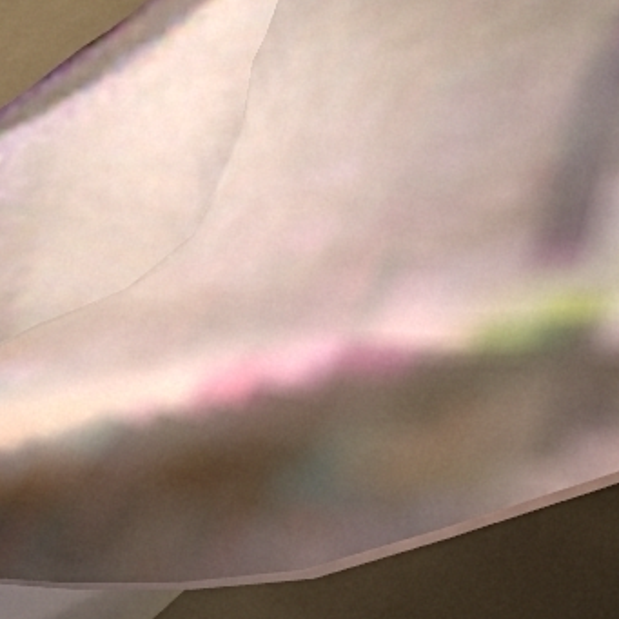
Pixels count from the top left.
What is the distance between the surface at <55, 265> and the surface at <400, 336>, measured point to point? 8.0 cm
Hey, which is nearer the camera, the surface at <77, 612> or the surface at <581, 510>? the surface at <77, 612>
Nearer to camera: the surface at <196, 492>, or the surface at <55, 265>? the surface at <196, 492>
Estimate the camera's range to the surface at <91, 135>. 12.7 cm
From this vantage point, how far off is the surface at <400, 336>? 4.1 cm
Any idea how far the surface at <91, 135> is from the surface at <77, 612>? 7.0 cm
